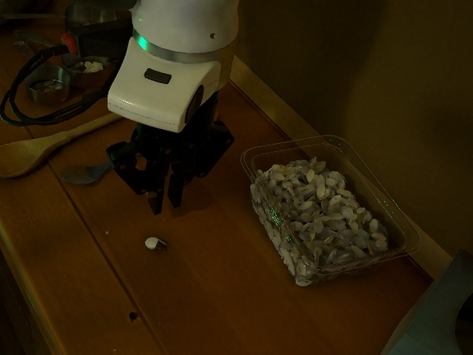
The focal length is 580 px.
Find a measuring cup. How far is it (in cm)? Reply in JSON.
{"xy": [39, 98], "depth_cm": 77.0}
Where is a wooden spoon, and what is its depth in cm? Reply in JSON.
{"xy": [16, 152], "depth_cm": 70.6}
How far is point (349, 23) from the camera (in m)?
0.638
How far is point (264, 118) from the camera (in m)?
0.805
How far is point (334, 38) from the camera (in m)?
0.663
